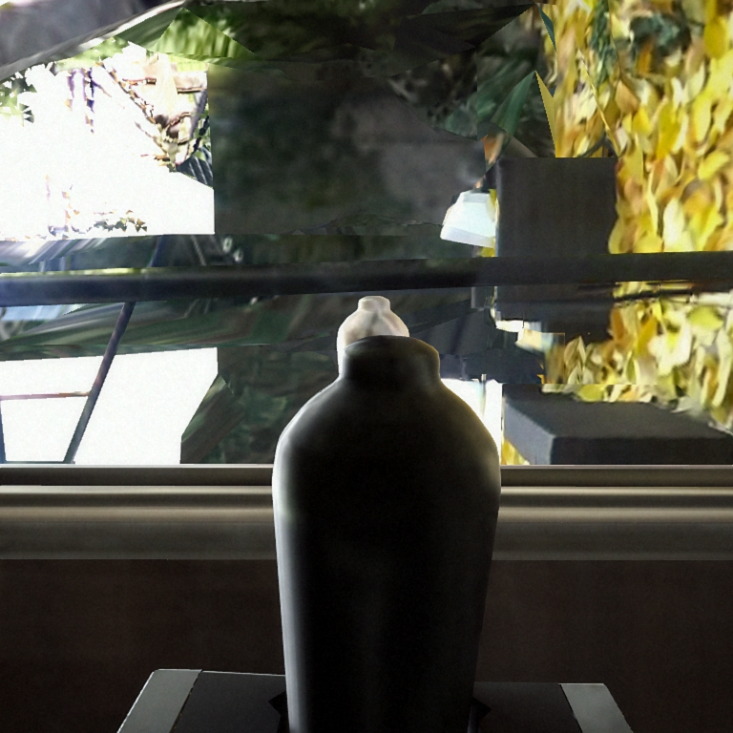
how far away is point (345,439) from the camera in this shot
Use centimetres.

6.5 centimetres.

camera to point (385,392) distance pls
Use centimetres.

6.7 centimetres.

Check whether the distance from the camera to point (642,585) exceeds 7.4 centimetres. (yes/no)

Yes.

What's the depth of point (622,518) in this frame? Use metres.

0.136 metres.

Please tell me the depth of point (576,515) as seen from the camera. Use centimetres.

13.7 centimetres.

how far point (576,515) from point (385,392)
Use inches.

3.2 inches.

